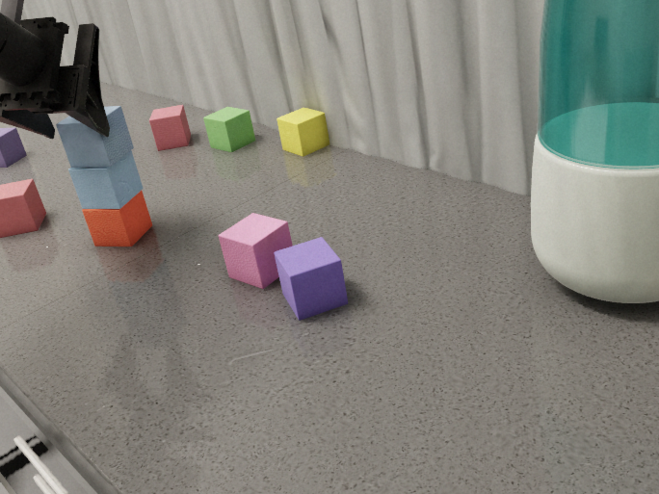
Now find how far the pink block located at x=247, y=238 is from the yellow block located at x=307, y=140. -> Close to 35.1 centimetres.
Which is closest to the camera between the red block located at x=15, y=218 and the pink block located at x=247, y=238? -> The pink block is nearer the lens.
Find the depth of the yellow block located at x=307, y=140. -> It's roughly 103.6 centimetres from the lens.
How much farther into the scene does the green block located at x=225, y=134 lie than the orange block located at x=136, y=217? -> Looks like 21.3 centimetres.
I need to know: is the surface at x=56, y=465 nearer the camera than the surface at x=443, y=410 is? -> No.
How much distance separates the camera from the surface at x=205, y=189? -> 99.1 centimetres from the camera.
